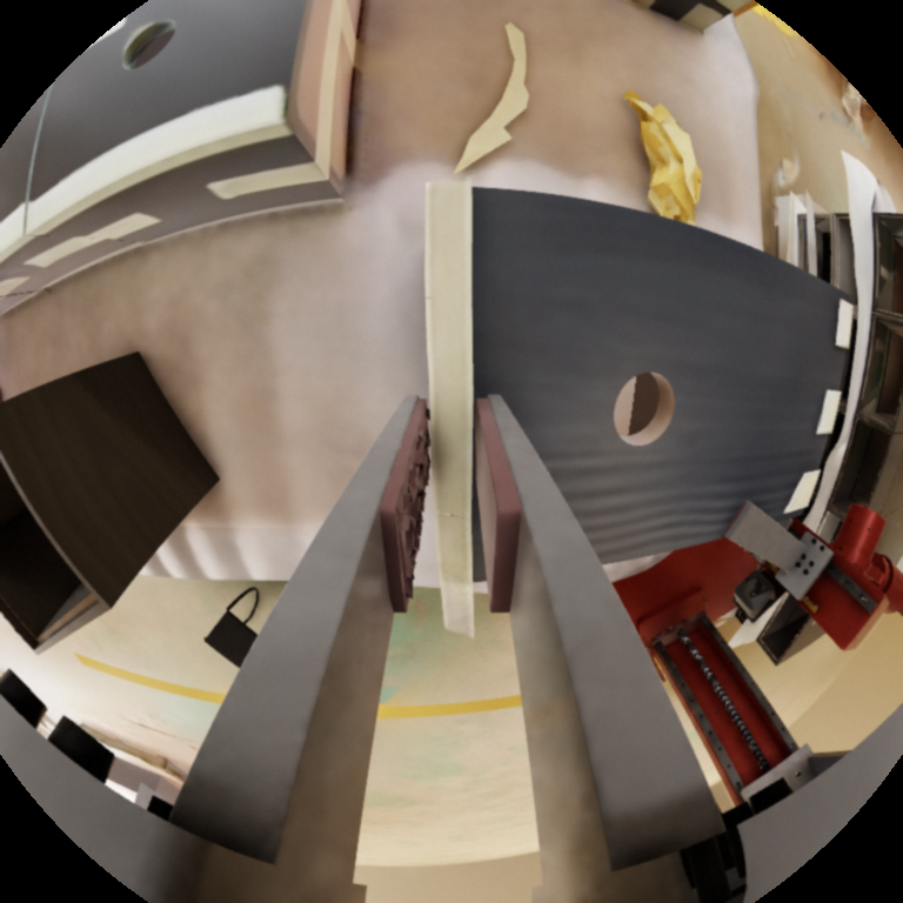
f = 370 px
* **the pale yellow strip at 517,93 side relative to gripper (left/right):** Right
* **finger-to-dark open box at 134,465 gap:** 0.19 m
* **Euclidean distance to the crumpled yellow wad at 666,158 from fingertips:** 0.23 m
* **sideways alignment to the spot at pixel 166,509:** 0.16 m left
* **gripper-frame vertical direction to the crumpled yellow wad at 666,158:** Up
